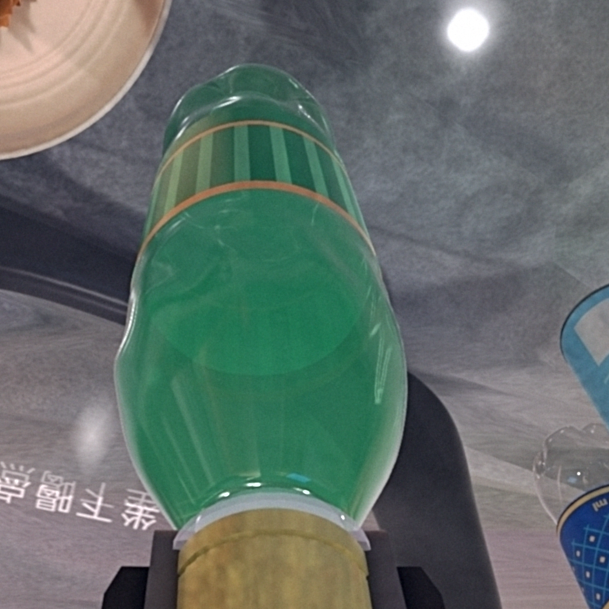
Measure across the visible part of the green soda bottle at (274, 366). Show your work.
Real span: about 5.8 cm
Endpoints: (113, 366), (406, 366)
Span in pixels = 406 - 113 = 293 px
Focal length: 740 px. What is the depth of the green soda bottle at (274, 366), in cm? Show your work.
Distance = focal length * real span / span in pixels = 740 * 5.8 / 293 = 14.6 cm
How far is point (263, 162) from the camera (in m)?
0.19
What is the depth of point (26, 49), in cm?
33.1
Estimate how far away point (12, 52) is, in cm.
33.2
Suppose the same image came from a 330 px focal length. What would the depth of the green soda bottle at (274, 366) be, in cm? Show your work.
Distance = focal length * real span / span in pixels = 330 * 5.8 / 293 = 6.5 cm
